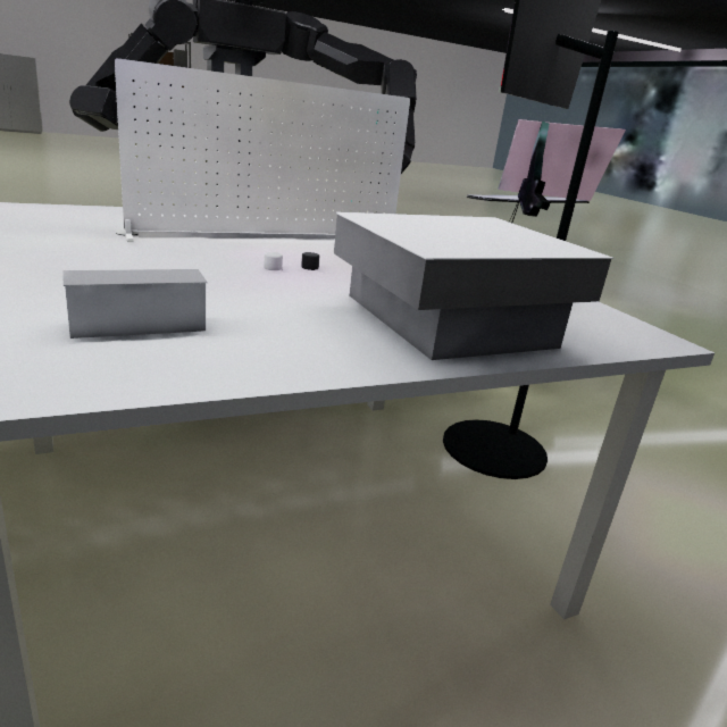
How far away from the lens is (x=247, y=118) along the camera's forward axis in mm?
1380

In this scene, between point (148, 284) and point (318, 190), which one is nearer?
point (148, 284)

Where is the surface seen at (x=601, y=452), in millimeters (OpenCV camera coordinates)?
(520, 195, 1268)

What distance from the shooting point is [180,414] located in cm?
69.0

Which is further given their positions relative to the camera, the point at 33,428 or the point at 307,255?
the point at 307,255

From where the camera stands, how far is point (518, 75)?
5.299ft

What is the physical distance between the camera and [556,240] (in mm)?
1010

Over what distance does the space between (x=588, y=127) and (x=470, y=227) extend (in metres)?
1.006

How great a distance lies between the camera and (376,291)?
1.037 metres

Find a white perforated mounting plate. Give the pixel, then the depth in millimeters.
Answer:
(126, 97), 1259 millimeters

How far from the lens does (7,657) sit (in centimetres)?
78.9

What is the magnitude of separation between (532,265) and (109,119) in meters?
1.424

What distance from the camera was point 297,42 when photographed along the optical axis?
183.1 centimetres

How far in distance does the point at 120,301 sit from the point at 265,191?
2.421ft

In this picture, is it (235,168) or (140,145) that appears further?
(235,168)

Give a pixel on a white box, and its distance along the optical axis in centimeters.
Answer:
(469, 273), 81.5 centimeters

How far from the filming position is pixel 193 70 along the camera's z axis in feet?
4.242

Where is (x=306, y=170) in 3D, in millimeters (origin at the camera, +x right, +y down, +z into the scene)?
(-148, -495, 1491)

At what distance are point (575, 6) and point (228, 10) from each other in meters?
1.044
